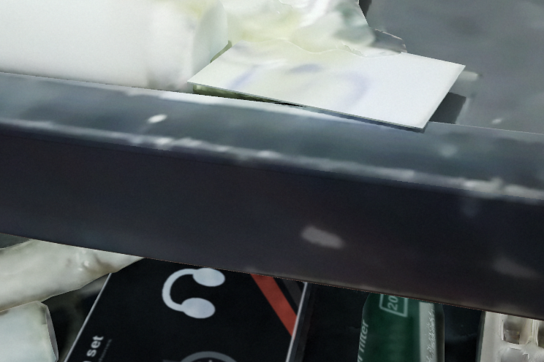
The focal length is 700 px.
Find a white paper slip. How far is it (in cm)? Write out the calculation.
Position in the image: (306, 83)
Edges: (223, 53), (444, 97)
Span in the image = √((444 - 223)² + (97 - 53)²) = 225 px
Real span ≈ 7.6 cm
Depth = focal length · real span / span in the image = 700 · 7.6 / 225 = 23.6 cm
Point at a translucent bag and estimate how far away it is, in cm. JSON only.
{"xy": [324, 16], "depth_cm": 25.7}
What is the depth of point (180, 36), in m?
0.216
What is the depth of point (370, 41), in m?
0.251
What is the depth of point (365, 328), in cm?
64.4
